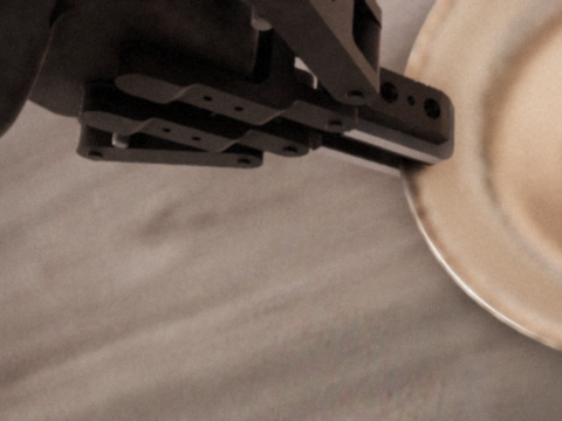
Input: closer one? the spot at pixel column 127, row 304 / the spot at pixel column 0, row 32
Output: The spot at pixel column 0, row 32
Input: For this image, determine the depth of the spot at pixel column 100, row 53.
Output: 21.2 cm
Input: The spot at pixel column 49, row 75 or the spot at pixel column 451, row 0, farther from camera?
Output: The spot at pixel column 451, row 0
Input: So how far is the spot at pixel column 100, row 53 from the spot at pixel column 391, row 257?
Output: 12.4 cm
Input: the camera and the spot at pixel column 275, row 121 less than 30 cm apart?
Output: Yes
